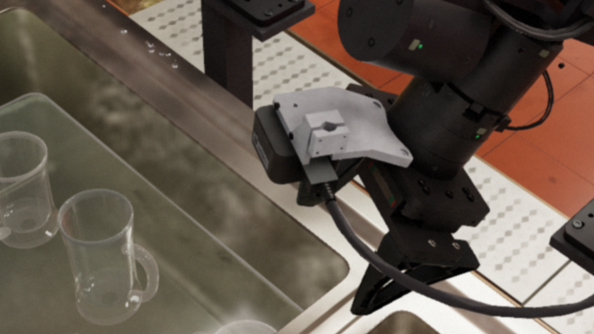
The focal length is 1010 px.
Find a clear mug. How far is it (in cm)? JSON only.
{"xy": [115, 201], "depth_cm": 106.0}
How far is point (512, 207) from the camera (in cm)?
208.8
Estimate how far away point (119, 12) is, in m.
1.093
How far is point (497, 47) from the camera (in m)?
0.552
